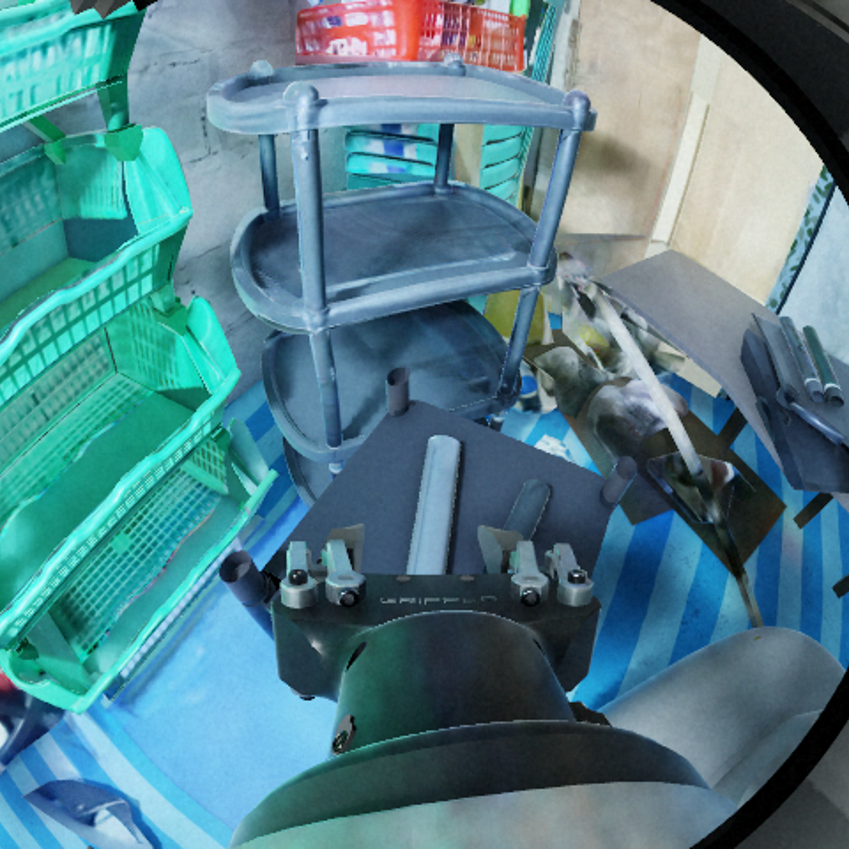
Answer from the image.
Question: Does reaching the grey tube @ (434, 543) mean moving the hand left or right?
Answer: Right, that's it.

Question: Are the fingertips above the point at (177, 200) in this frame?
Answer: No.

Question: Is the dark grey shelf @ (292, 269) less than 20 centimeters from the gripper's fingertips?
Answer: No

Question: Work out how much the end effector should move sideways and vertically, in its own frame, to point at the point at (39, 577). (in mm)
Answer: You'd move 402 millimeters left and 118 millimeters down.

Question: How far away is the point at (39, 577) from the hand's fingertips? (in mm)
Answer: 437 millimeters away.

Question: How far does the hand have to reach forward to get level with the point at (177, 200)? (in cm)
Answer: Estimated 18.3 centimeters.

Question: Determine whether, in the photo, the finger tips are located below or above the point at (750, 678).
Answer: The finger tips appear above the point at (750, 678) in the photo.

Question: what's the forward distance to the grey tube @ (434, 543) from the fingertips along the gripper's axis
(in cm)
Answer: About 14.0 centimeters, forward only.

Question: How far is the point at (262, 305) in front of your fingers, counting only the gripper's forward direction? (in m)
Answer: Around 0.253 meters to go.

